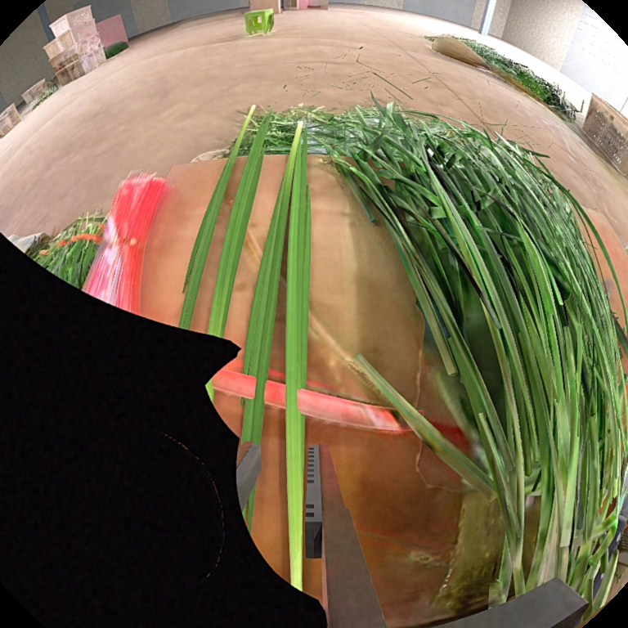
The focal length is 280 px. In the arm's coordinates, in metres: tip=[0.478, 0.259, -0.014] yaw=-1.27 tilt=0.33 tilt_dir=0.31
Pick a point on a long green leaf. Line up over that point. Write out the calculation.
Long green leaf: at (296, 257)
Going straight down, the gripper lands at: (291, 453)
Offset right in the picture ~ 0.000 m
Offset up in the picture ~ 0.119 m
Picture right, in the arm's axes = (cos(yaw), sin(yaw)) = (cos(-1.27), sin(-1.27)) = (0.296, -0.955)
Picture up, in the arm's axes = (-sin(yaw), cos(yaw)) = (0.955, 0.296)
Move = offset right * picture right + offset up * picture up = 0.000 * (0.296, -0.955) + 0.119 * (0.955, 0.296) = (0.114, 0.035) m
Goal = tip + move = (0.478, 0.259) + (0.114, 0.035) = (0.592, 0.294) m
Distance to move = sqrt(0.114**2 + 0.035**2) = 0.119 m
Lined up to begin with (within 0.02 m)? 0.119 >= 0.02, so no
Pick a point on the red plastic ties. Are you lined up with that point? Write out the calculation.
Red plastic ties: at (130, 197)
Going straight down, the gripper lands at: (291, 453)
Offset right in the picture ~ -0.144 m
Offset up in the picture ~ 0.179 m
Picture right, in the arm's axes = (cos(yaw), sin(yaw)) = (cos(-1.27), sin(-1.27)) = (0.296, -0.955)
Picture up, in the arm's axes = (-sin(yaw), cos(yaw)) = (0.955, 0.296)
Move = offset right * picture right + offset up * picture up = -0.144 * (0.296, -0.955) + 0.179 * (0.955, 0.296) = (0.128, 0.191) m
Goal = tip + move = (0.478, 0.259) + (0.128, 0.191) = (0.606, 0.450) m
Distance to move = sqrt(0.128**2 + 0.191**2) = 0.230 m
Lined up (within 0.02 m)? 0.230 >= 0.02, so no
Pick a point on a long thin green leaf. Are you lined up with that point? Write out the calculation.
Long thin green leaf: at (218, 195)
Going straight down, the gripper lands at: (291, 453)
Offset right in the picture ~ -0.067 m
Offset up in the picture ~ 0.186 m
Picture right, in the arm's axes = (cos(yaw), sin(yaw)) = (cos(-1.27), sin(-1.27)) = (0.296, -0.955)
Picture up, in the arm's axes = (-sin(yaw), cos(yaw)) = (0.955, 0.296)
Move = offset right * picture right + offset up * picture up = -0.067 * (0.296, -0.955) + 0.186 * (0.955, 0.296) = (0.158, 0.119) m
Goal = tip + move = (0.478, 0.259) + (0.158, 0.119) = (0.636, 0.378) m
Distance to move = sqrt(0.158**2 + 0.119**2) = 0.198 m
Lined up (within 0.02 m)? 0.198 >= 0.02, so no
